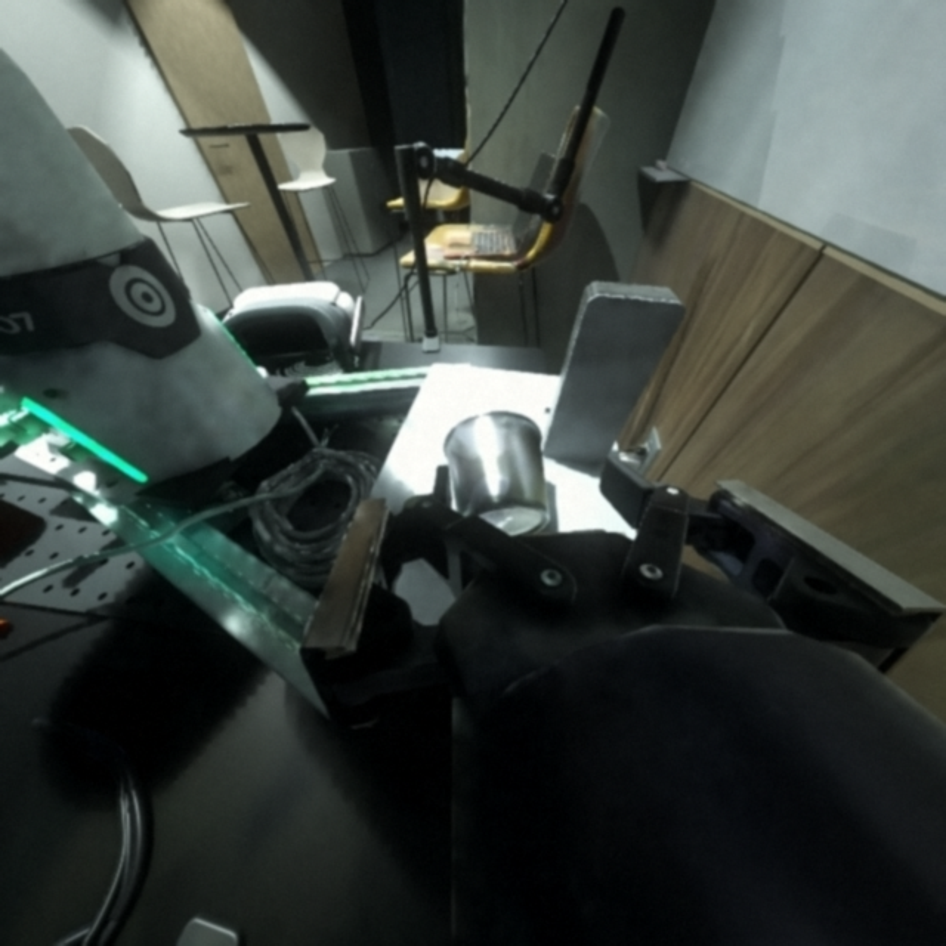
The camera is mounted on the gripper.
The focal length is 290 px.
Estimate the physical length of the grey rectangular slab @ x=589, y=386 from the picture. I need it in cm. Approximately 12.8 centimeters.
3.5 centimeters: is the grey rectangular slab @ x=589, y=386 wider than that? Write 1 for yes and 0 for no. 1
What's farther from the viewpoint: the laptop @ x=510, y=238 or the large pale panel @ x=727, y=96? The laptop.
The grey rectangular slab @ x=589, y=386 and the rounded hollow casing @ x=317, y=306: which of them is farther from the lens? The rounded hollow casing.
